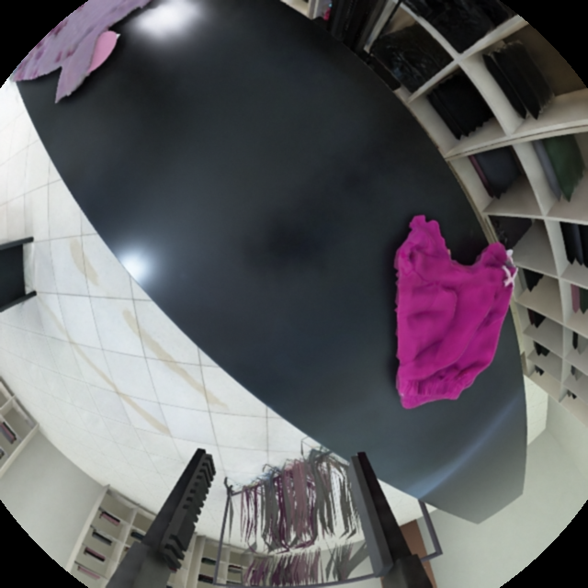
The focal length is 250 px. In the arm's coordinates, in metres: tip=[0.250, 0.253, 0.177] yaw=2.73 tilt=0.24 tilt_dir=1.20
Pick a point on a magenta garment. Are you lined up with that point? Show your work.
Magenta garment: pixel (468, 311)
Spot straight below the gripper: (286, 316)
Gap right in the image ≈ 0.198 m
Gap up in the image ≈ 0.008 m
Image right, in the arm's axes = (cos(yaw), sin(yaw)) = (cos(2.73), sin(2.73)) = (-0.916, 0.400)
Image up, in the arm's axes = (-sin(yaw), cos(yaw)) = (-0.400, -0.916)
Move = gap right * image right + gap up * image up = 0.198 * (-0.916, 0.400) + 0.008 * (-0.400, -0.916) = (-0.185, 0.072) m
Target = tip + move = (0.250, 0.253) + (-0.185, 0.072) = (0.065, 0.325) m
Length of the move = sqrt((-0.185)^2 + 0.072^2) = 0.199 m
Lined up (within 0.02 m)? 0.199 >= 0.02, so no
